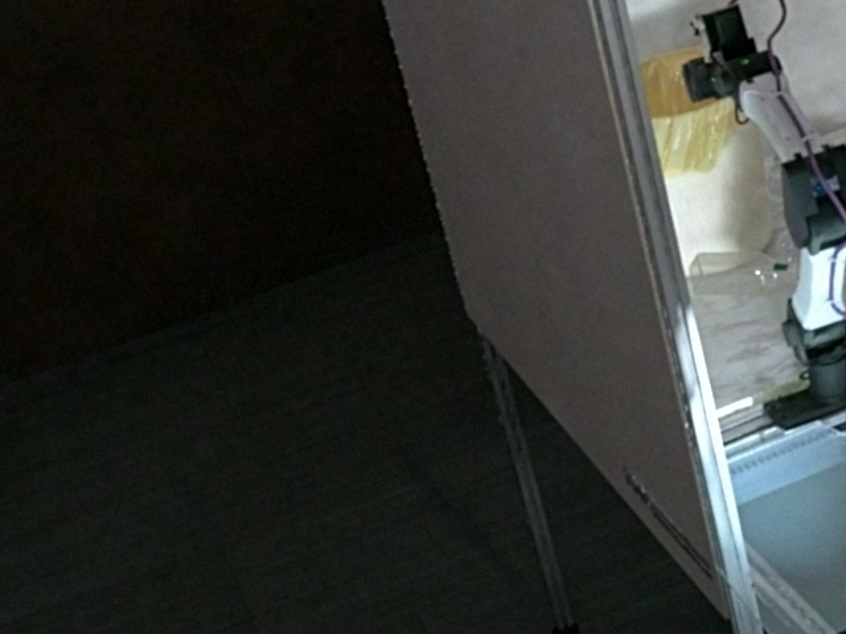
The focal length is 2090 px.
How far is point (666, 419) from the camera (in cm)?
269.1
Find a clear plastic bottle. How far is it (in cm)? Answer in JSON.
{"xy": [715, 276], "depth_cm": 334.4}
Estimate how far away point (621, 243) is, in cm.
260.3
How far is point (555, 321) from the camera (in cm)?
307.8
